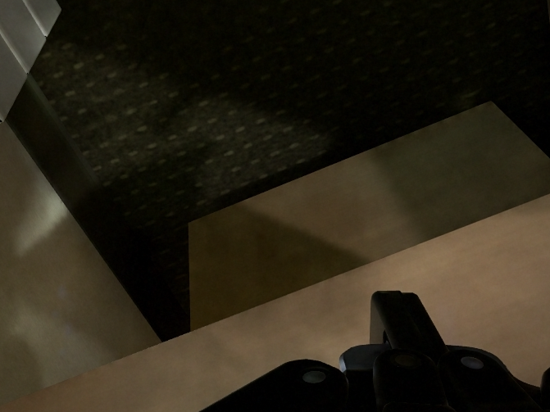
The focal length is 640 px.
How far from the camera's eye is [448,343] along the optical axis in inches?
8.75

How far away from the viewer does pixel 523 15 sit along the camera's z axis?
77.0cm

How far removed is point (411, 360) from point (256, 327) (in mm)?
149

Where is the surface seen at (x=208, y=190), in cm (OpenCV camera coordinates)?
(-8.7, -2.0, 84.4)

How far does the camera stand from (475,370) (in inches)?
4.63

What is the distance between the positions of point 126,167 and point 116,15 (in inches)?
7.53

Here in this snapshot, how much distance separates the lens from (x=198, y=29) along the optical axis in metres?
0.728

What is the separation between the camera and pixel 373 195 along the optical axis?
680mm

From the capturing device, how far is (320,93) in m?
0.790

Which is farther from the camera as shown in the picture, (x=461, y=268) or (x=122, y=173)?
(x=122, y=173)

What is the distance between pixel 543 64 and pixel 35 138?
614 millimetres

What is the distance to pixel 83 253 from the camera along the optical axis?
709 millimetres

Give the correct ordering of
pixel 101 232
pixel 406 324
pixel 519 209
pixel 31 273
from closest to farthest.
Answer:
pixel 406 324
pixel 519 209
pixel 31 273
pixel 101 232

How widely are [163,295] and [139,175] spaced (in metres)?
0.182

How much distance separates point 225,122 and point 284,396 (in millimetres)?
701

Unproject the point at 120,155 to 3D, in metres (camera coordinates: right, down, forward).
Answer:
(-0.192, -0.063, 0.800)

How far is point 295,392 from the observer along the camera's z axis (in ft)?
0.363

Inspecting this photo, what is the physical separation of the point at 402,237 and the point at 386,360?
0.500 m

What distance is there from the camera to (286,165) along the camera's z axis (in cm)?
83.9

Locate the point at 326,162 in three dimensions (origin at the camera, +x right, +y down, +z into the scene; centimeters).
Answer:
(6.8, -5.7, 84.5)

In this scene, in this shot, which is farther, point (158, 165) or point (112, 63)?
point (158, 165)

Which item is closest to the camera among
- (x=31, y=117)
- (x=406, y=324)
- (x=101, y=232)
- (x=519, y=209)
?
(x=406, y=324)

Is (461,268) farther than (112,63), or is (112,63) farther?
(112,63)
